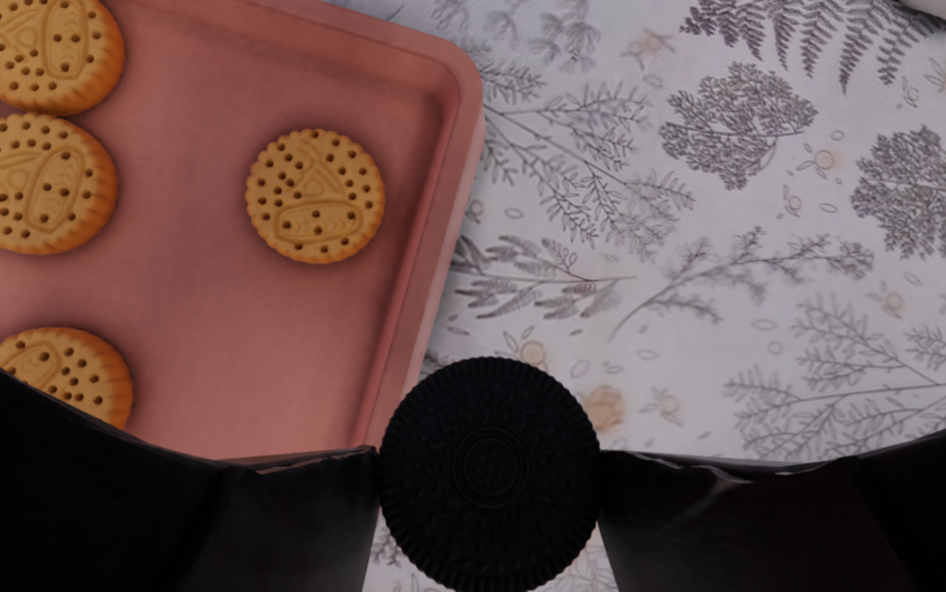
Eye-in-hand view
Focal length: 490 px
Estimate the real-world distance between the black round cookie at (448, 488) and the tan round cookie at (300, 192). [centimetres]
about 12.3 centimetres

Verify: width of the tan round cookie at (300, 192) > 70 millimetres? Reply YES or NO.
NO

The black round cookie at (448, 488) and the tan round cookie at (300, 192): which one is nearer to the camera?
the black round cookie

